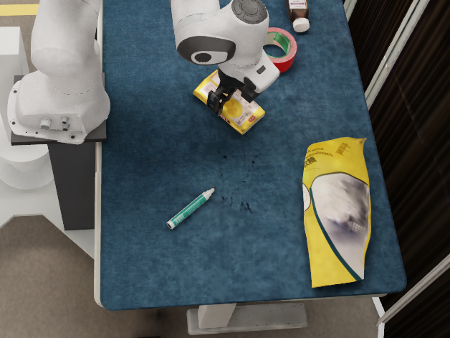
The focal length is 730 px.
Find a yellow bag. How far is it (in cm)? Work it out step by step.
Position in the image: (335, 197)
Edges: (332, 139), (341, 283)
Size in the image = √((341 - 332)² + (283 - 139)²) = 144 px
True size ≈ 29.8 cm
Depth = focal length · true size / size in the image = 730 · 29.8 / 144 = 151.1 cm
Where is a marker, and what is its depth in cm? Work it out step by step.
Position in the image: (193, 204)
Edges: (168, 226), (215, 187)
Size in the image = √((215 - 168)² + (226 - 187)²) = 61 px
True size ≈ 13.2 cm
Depth = focal length · true size / size in the image = 730 · 13.2 / 61 = 158.0 cm
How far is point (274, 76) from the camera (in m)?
1.458
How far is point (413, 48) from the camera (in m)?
1.673
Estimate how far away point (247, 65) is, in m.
1.438
